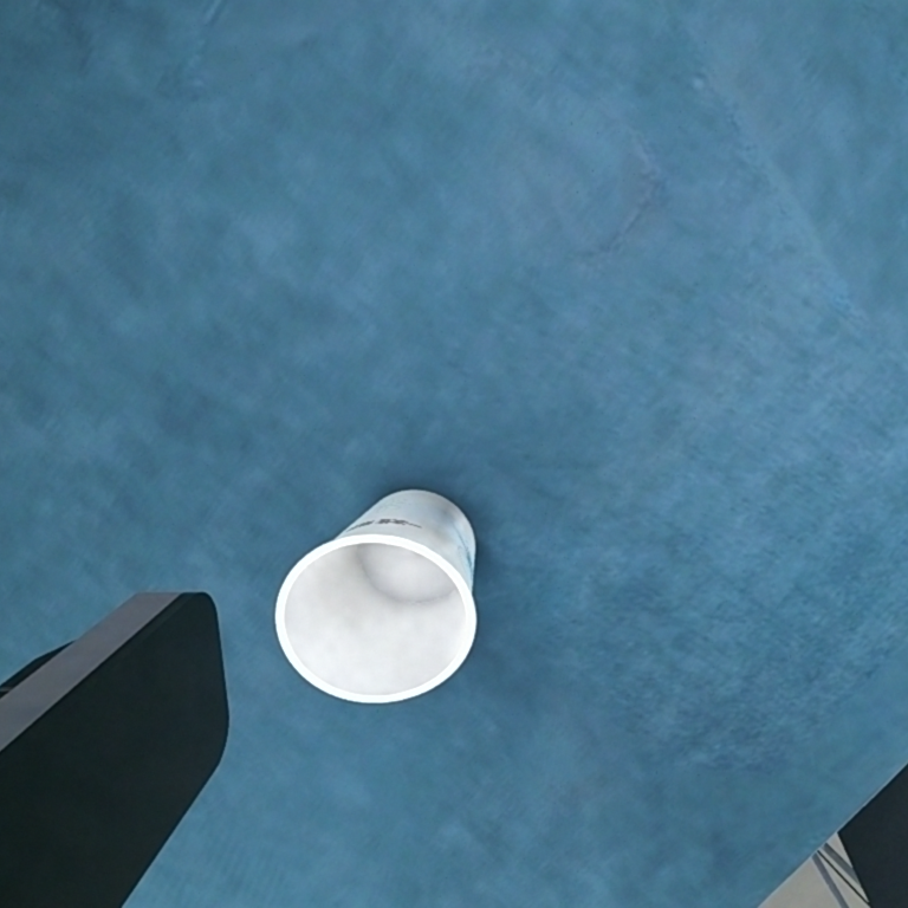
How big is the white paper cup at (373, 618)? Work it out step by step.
Physical size ≈ 8.7 cm
Edge pixels: (300, 673), (475, 544)
Apparent size = √((475 − 300)² + (673 − 544)²) = 217 px
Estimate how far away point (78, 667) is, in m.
0.07
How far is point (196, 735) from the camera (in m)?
0.09
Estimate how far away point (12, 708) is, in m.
0.06
